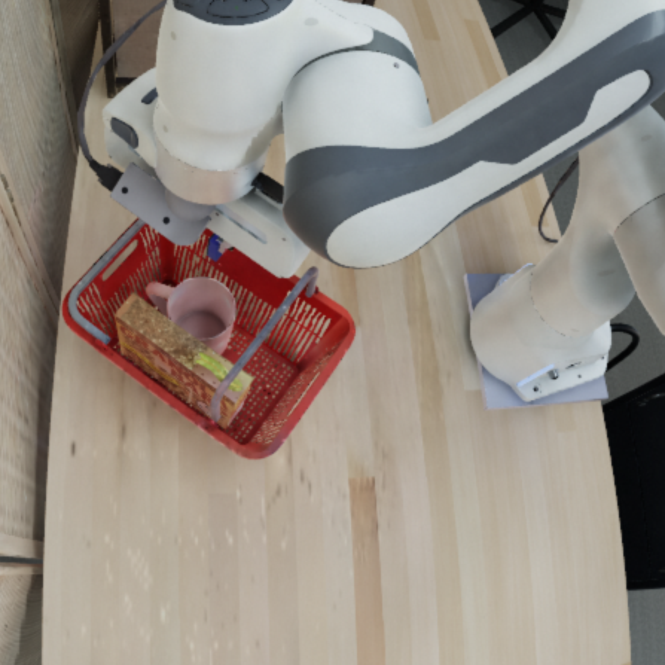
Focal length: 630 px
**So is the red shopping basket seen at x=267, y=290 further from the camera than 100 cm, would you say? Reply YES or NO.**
NO

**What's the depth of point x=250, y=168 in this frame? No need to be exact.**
approximately 43 cm

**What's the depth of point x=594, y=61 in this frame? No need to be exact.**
approximately 28 cm

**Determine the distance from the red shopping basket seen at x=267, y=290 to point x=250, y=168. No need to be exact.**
approximately 31 cm

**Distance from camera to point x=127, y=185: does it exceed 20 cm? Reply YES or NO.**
YES

